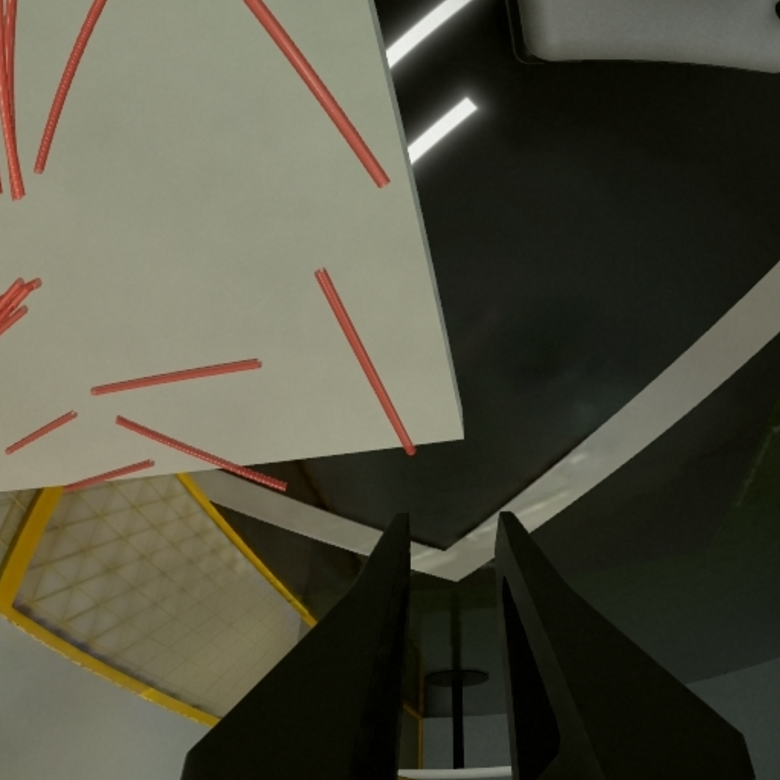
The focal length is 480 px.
(1) how much further forward from the fingertips to the loose red straw at (318, 87)
Measure in mm.
Solution: Approx. 110 millimetres
(2) pointing line of jaws within 50 millimetres of the spot at (267, 367)
(yes/no)
Solution: No
(3) Sideways, where's the loose red straw at (318, 87) compared to the fingertips? Measure in mm.
Solution: Left by 47 millimetres
(4) How far to the left or right of where the gripper is pointing is the spot at (67, 185)? Measure in mm.
Solution: Left by 179 millimetres
